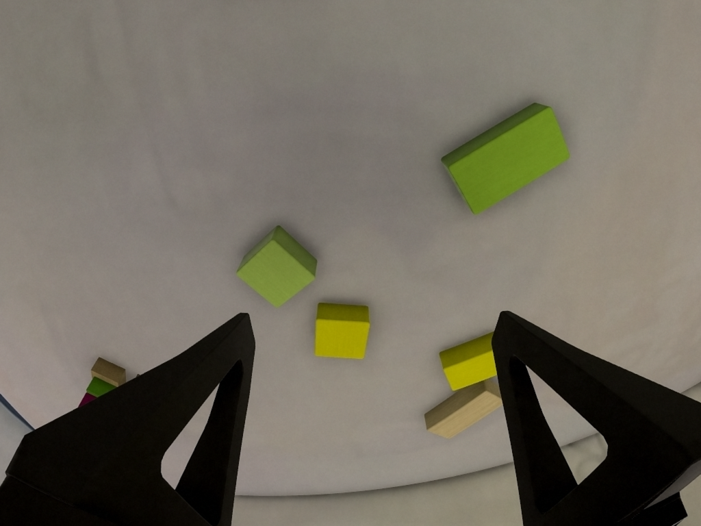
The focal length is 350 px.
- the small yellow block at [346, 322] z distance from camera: 0.18 m.
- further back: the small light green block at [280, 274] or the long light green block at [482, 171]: The small light green block.
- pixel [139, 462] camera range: 0.04 m.
